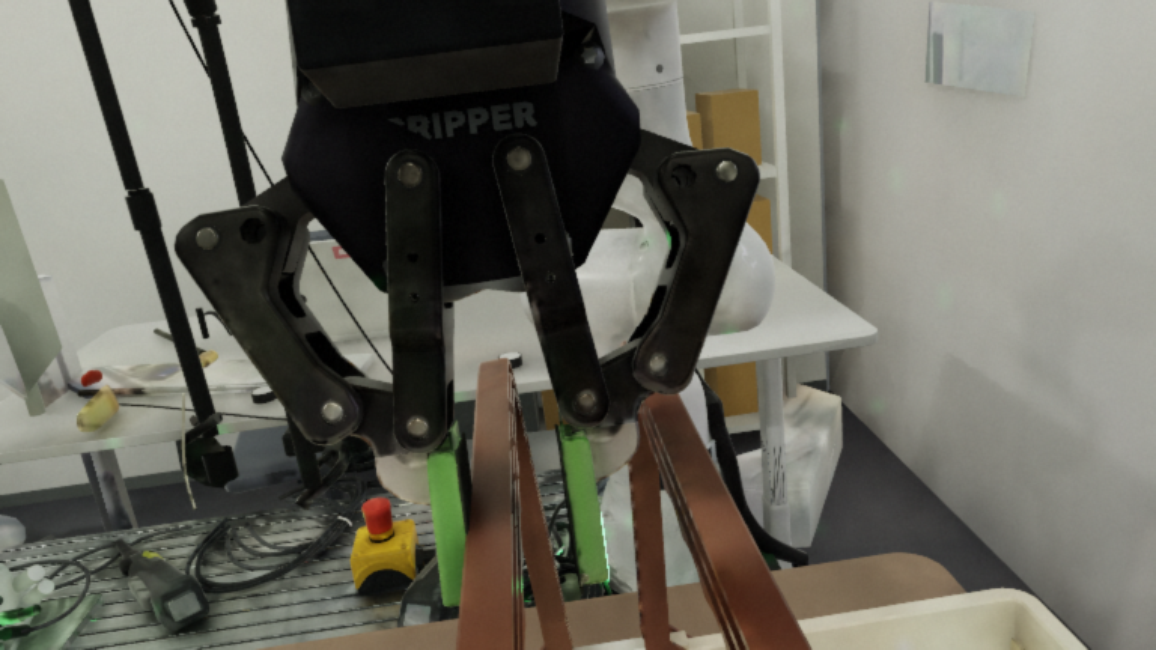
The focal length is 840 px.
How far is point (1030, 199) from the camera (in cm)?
182.7
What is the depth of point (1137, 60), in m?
1.465
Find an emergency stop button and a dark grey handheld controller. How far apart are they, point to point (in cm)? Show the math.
Emergency stop button: pixel (395, 549), depth ~ 100.3 cm
Dark grey handheld controller: pixel (161, 589), depth ~ 100.2 cm
Difference across the image ~ 28.1 cm
Depth difference = 100.3 - 100.2 = 0.1 cm
Total distance = sqrt(difference across the image**2 + depth difference**2) = sqrt(28.1**2 + 0.1**2) = 28.1 cm
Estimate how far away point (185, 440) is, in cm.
125.0
